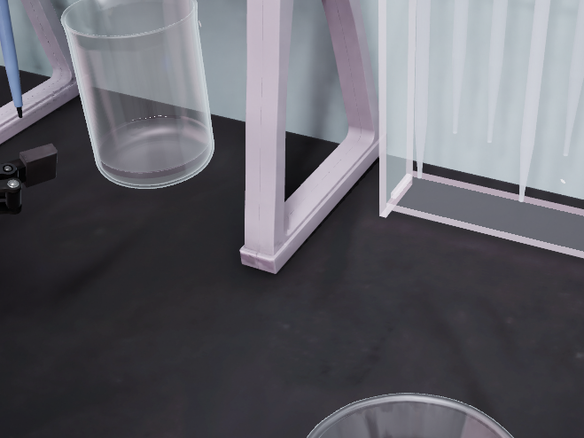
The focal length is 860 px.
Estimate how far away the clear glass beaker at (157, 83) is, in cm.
58.2
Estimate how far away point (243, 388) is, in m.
0.456
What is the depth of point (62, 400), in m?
0.455
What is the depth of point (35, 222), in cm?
59.2
